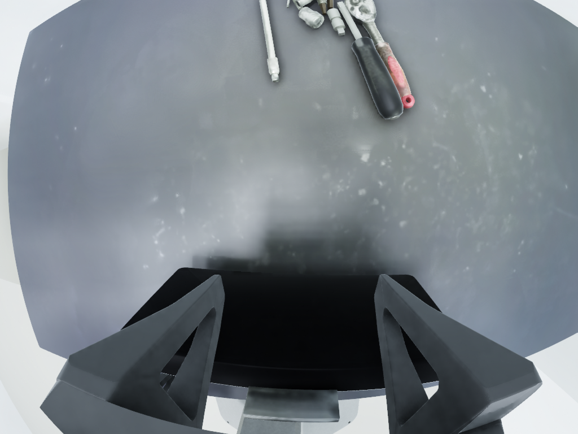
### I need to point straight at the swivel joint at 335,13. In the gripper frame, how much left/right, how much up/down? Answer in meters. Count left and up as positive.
(-0.034, 0.160)

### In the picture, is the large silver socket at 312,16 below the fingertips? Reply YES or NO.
NO

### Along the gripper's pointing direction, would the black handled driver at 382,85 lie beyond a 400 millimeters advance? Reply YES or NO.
NO

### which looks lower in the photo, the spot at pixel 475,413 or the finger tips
the spot at pixel 475,413

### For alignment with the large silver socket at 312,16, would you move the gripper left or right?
right

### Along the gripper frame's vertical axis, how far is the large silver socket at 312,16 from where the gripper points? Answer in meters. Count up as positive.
0.154

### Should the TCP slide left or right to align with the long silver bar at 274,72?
left

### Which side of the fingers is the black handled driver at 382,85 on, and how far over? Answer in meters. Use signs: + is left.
-0.075

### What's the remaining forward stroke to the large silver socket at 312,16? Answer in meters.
0.205

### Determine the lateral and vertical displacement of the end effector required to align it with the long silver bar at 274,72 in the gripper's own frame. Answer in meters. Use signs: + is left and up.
(0.027, 0.092)

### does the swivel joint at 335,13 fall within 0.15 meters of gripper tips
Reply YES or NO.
NO

